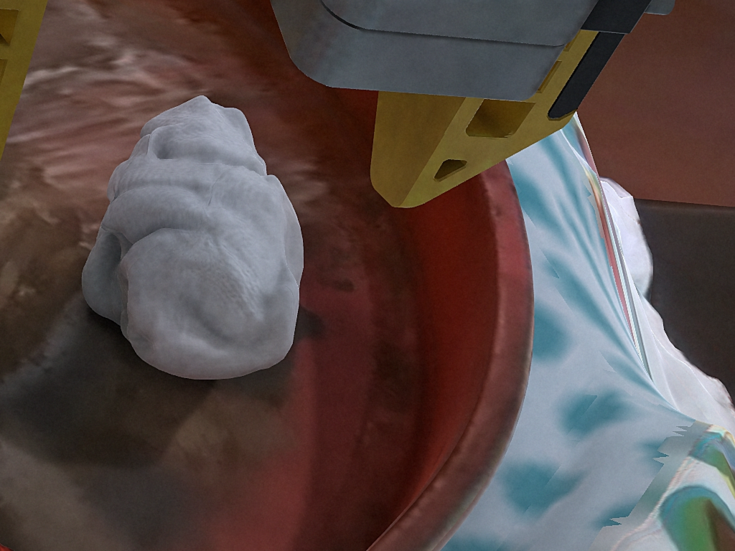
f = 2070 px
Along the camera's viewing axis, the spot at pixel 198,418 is 46 cm out.
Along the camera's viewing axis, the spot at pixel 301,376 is 48 cm out.
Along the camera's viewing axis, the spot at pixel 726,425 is 75 cm out.
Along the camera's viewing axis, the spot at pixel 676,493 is 47 cm out.
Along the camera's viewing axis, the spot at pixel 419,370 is 50 cm out.
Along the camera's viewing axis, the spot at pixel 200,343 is 44 cm out.
